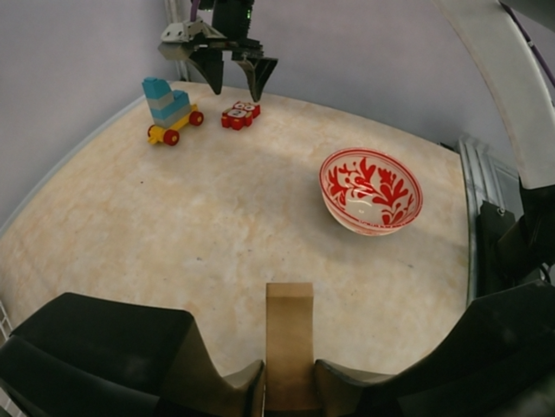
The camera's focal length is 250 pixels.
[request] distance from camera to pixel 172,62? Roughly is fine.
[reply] about 23 inches
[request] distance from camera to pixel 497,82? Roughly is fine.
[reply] about 5 inches
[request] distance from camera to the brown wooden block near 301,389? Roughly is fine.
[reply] about 4 inches
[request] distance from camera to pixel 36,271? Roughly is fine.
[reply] about 9 inches
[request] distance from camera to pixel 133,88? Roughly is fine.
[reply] about 20 inches
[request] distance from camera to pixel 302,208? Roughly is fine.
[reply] about 12 inches
